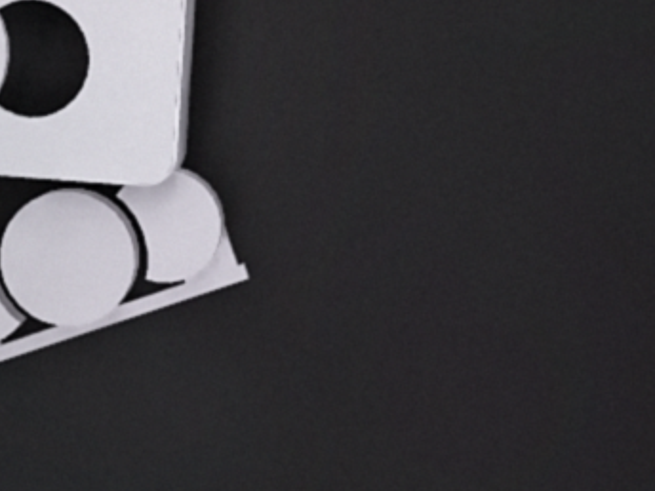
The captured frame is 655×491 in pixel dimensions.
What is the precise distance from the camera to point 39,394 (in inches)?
7.02

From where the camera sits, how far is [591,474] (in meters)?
0.176

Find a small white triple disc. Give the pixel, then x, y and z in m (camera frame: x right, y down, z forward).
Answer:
(88, 240), at (-0.019, 0.000, 0.174)

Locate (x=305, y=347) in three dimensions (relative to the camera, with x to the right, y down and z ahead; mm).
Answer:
(-2, 8, 177)

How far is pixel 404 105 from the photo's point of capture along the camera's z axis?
17.4cm

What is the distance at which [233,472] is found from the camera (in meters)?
0.178

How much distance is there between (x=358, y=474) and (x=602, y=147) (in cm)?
3.3

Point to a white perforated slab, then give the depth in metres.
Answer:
[132, 84], 0.169 metres

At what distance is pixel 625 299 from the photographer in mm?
175

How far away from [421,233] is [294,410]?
1.8 centimetres

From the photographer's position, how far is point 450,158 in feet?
0.571

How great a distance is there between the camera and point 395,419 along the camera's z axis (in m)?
0.177

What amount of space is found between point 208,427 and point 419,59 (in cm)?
3.4

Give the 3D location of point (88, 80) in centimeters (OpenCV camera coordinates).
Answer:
(-1.8, -1.3, 16.9)

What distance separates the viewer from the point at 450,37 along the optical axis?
0.567ft

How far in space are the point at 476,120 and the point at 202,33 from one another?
2.3 centimetres
